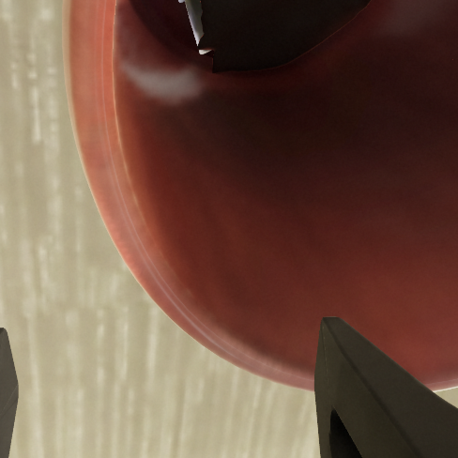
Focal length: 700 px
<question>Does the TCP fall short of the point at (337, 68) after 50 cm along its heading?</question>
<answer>No</answer>
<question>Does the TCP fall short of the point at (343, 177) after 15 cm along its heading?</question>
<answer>Yes</answer>
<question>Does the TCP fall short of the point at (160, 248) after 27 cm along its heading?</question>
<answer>No</answer>
